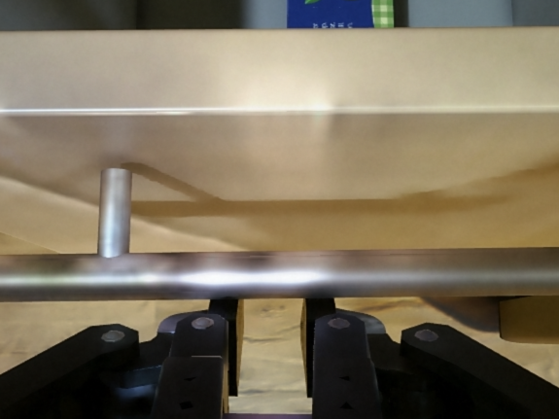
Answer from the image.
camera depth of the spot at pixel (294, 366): 80.6 centimetres
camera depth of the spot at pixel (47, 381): 13.0 centimetres
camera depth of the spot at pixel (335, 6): 37.2 centimetres
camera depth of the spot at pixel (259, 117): 14.3 centimetres
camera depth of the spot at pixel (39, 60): 14.3 centimetres
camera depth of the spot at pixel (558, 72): 14.0 centimetres
